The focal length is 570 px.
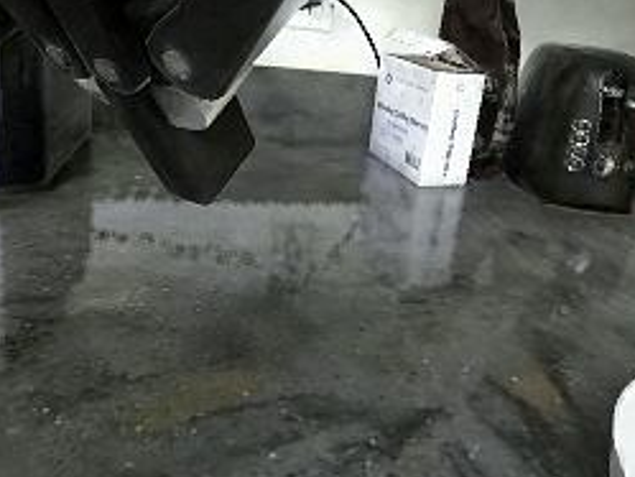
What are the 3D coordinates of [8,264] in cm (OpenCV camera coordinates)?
(-21.9, 1.3, 45.0)

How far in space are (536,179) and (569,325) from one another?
28.2 centimetres

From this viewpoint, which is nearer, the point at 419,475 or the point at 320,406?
the point at 419,475

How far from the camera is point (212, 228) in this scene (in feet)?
1.748

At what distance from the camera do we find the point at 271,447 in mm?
311

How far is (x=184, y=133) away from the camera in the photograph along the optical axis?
120mm

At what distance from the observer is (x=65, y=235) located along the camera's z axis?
1.627 ft

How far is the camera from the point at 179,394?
34.1cm

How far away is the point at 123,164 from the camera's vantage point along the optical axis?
66.0cm

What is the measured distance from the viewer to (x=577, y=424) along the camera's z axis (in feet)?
1.111

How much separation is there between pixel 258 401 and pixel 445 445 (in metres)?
0.103

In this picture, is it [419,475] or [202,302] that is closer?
[419,475]

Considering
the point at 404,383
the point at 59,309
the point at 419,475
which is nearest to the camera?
the point at 419,475

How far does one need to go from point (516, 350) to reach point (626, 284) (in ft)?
0.583

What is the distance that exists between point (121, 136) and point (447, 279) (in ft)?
1.568

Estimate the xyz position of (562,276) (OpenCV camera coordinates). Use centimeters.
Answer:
(22.1, 3.2, 50.5)

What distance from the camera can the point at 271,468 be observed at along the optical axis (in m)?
0.300
